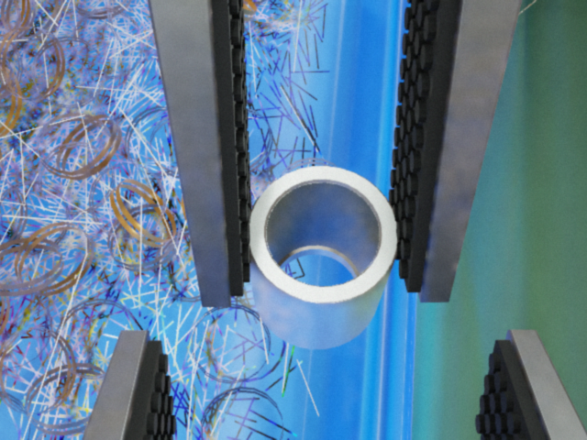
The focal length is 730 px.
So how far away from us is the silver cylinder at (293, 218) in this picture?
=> 133 mm
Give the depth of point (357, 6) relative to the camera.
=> 297 mm
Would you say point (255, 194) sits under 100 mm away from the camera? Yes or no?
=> no
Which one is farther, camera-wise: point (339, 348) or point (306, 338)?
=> point (339, 348)
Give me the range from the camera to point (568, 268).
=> 268 mm
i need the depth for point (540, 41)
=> 311 mm
